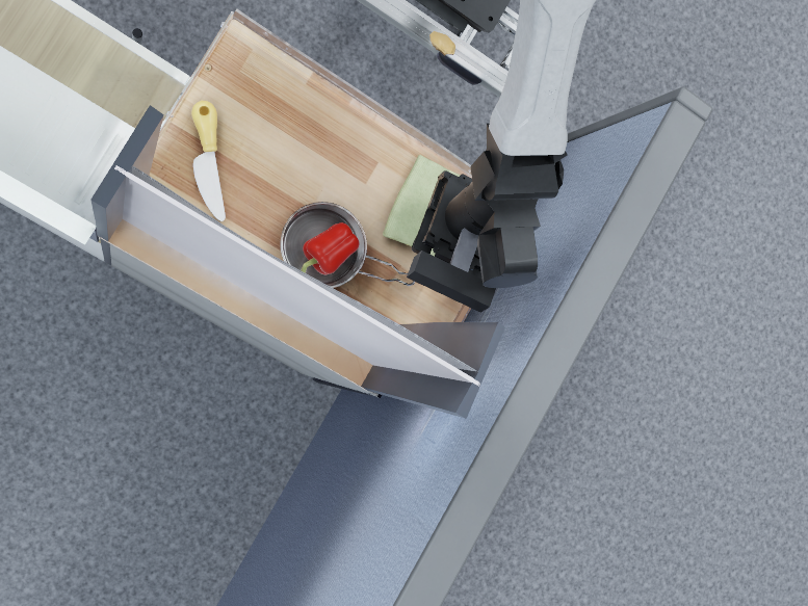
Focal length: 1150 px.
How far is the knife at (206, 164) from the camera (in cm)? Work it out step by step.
Actual size: about 12.4 cm
Edge pixels: (201, 99), (211, 212)
Apparent size = sqrt((211 - 201)^2 + (212 - 99)^2) = 113 px
Distance from the camera = focal length * actual size / apparent size = 1150 * 12.4 / 113 = 126.2 cm
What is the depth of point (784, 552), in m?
2.27
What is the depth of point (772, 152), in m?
2.22
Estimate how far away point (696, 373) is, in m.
2.19
